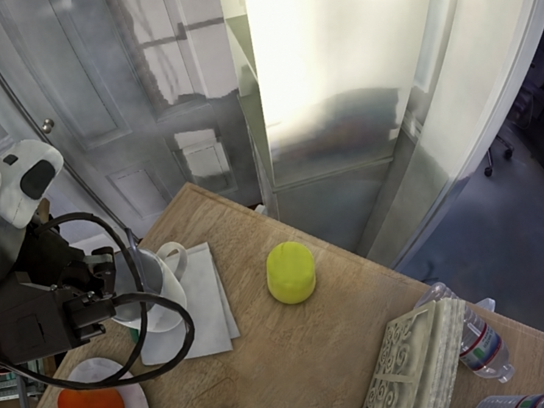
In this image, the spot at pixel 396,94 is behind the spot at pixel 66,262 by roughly 275 millimetres.
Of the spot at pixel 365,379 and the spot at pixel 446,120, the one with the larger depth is the spot at pixel 446,120.
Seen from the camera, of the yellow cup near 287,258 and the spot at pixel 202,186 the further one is the spot at pixel 202,186.
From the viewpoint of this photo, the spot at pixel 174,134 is 1047 millimetres away.
